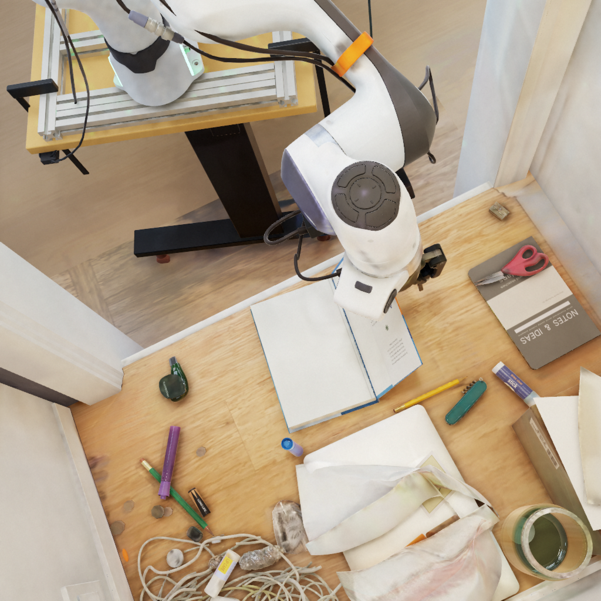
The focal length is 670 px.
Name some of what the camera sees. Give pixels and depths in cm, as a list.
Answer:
- tangled white cables (285, 577): 101.9 cm
- white bag (331, 498): 105.1 cm
- papers (561, 422): 89.4 cm
- grey notebook (540, 332): 111.4 cm
- yellow pencil (421, 398): 110.5 cm

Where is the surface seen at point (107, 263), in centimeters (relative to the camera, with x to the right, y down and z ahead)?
(-60.9, -11.8, 210.8)

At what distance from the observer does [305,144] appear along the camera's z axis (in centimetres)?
72.3

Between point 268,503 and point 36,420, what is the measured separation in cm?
39.3

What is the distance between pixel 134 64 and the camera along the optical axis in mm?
1235

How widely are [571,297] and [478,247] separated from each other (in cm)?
17.9

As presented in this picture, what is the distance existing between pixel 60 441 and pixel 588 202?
0.94 metres

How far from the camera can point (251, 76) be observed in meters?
1.34

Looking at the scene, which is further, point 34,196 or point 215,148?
point 34,196

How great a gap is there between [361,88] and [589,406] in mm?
516

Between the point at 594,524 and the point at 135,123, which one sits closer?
the point at 594,524

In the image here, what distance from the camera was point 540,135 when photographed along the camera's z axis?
1081 millimetres

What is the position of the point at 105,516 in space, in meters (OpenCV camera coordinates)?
(-0.327, 0.361, 1.117)

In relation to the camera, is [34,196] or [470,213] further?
[34,196]

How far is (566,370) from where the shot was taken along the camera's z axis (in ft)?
3.59

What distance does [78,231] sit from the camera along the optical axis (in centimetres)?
216.0

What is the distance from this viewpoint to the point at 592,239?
1107 mm

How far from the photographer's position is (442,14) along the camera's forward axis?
224.3 centimetres
